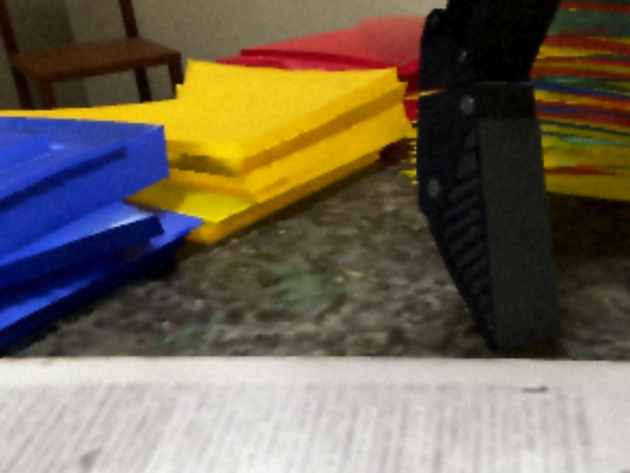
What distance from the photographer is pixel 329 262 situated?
378 millimetres

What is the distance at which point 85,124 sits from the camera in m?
0.412

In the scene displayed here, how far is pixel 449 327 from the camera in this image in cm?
31.1

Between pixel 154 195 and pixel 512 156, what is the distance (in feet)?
0.804

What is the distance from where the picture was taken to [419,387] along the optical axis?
21.2 cm

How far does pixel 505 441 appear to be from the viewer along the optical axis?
0.620 feet

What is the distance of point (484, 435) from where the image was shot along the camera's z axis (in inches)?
7.57

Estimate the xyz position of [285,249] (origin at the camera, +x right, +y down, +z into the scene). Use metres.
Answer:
(-0.012, 0.006, 0.397)

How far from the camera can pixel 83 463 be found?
0.669ft

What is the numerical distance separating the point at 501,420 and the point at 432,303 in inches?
5.32

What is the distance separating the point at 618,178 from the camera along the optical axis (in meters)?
0.408

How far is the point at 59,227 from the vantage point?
0.348 meters

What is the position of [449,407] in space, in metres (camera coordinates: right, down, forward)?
(0.034, 0.043, 0.204)

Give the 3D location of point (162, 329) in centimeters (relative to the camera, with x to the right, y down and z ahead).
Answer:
(-5.8, 3.7, 33.8)

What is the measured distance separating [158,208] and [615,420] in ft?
0.892

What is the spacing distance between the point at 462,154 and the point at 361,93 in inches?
9.31

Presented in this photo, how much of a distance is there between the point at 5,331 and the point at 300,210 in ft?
0.523
